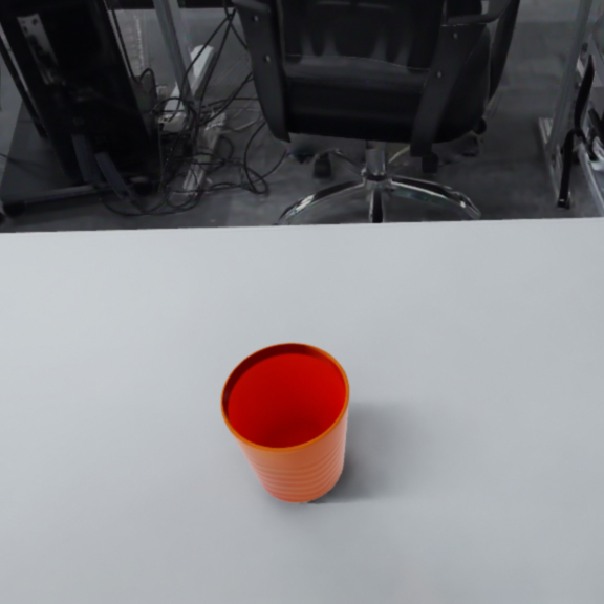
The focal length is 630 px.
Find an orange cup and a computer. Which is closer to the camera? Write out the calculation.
Orange cup: pixel (290, 458), depth ~ 32.2 cm
Computer: pixel (98, 103), depth ~ 150.0 cm
Depths: 32.2 < 150.0
Closer to the camera: orange cup
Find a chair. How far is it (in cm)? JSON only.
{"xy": [408, 60], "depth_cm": 114.6}
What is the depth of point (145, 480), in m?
0.388
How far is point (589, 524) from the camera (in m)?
0.365
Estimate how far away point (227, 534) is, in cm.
36.5
